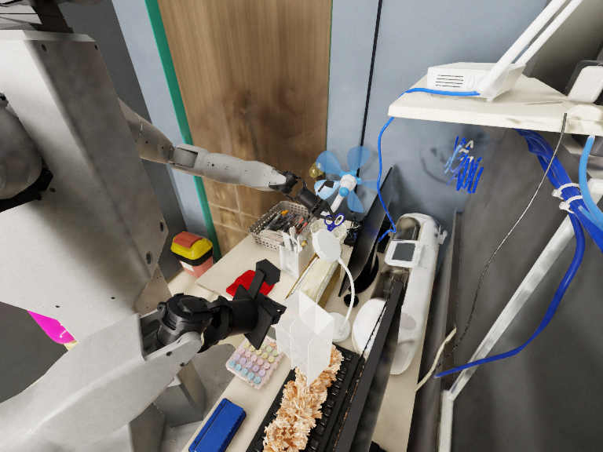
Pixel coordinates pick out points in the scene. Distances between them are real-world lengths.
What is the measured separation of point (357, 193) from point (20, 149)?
1.045 m

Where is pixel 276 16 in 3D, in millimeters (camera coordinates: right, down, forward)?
(-95, -809, 994)

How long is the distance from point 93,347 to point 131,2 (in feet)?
5.136

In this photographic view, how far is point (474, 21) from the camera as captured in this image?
2.385 ft

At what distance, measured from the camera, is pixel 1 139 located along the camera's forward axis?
326 mm

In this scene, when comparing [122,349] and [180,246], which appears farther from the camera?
[180,246]

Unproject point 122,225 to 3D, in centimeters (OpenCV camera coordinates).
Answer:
(-32.3, -0.1, 46.4)

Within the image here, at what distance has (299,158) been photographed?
1278 millimetres

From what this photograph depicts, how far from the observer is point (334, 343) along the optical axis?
75.6cm

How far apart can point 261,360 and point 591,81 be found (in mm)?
802

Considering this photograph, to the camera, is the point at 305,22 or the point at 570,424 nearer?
the point at 570,424

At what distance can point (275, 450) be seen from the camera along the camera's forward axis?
0.506m

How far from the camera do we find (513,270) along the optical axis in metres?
0.372

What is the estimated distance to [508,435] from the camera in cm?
26.4

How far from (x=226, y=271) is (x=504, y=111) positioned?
3.050ft

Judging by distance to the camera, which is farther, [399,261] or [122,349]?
[399,261]

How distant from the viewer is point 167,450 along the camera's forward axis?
0.947 m
